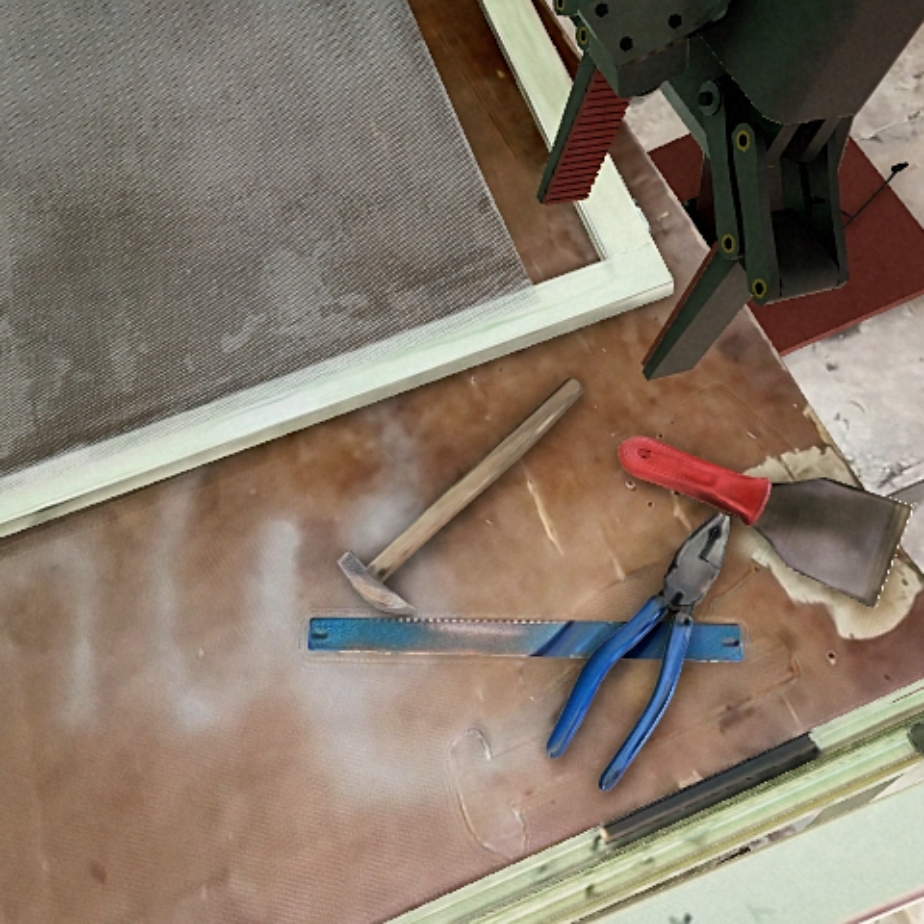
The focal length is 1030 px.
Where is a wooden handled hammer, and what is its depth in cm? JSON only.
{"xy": [364, 578], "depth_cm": 77.0}
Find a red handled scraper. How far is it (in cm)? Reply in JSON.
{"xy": [834, 536], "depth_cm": 73.4}
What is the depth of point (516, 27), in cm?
95.8
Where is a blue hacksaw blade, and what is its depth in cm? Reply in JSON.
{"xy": [372, 632], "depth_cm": 76.7}
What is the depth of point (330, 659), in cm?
76.6
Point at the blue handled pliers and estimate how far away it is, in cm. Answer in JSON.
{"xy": [684, 590], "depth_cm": 73.0}
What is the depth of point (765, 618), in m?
0.729
